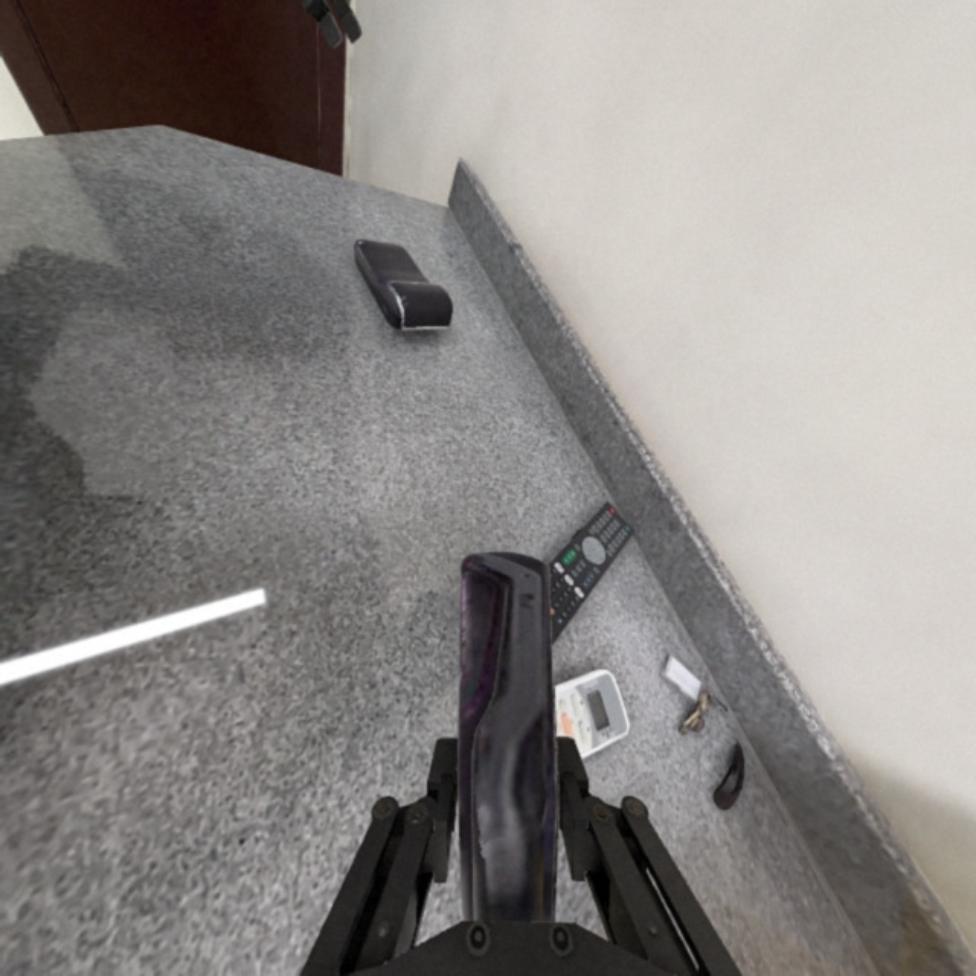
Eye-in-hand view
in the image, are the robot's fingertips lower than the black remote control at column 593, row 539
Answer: yes
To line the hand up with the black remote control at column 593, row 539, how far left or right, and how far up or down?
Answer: 114 mm to the right, 34 mm up
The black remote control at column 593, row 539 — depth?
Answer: ~359 mm
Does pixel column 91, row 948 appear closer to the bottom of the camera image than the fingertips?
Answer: yes
